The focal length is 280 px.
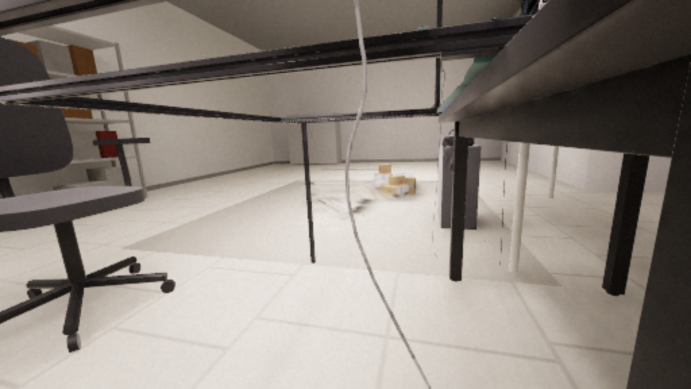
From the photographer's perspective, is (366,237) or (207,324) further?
(366,237)

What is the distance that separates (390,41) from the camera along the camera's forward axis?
25.2cm

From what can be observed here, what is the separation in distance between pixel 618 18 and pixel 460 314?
1116 millimetres

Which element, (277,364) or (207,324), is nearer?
(277,364)

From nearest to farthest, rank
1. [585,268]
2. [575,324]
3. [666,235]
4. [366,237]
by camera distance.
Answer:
[666,235] < [575,324] < [585,268] < [366,237]

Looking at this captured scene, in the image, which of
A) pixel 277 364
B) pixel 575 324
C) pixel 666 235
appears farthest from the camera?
pixel 575 324

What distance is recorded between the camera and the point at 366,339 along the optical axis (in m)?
0.931

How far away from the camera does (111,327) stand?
41.25 inches

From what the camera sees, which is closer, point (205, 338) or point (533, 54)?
point (533, 54)

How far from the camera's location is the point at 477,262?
143.9 cm

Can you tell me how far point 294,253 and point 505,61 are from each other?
1.555 metres

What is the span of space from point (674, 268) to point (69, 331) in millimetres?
1399

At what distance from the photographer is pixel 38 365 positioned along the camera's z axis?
0.880 metres

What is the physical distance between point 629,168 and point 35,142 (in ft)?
7.710

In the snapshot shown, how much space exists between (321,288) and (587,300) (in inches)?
41.91

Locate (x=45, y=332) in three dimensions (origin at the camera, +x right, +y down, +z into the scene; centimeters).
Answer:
(-110.9, 51.1, 103.3)

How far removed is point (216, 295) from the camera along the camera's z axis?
123.8 cm

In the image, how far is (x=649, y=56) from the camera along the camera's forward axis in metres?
0.167

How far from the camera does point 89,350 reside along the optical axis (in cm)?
93.4

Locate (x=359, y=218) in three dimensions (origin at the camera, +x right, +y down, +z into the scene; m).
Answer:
(0.116, 0.194, 2.297)

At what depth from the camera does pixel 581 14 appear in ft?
0.391

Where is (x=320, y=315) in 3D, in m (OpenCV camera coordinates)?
(-0.095, 0.461, 1.068)

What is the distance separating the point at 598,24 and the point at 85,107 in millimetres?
705
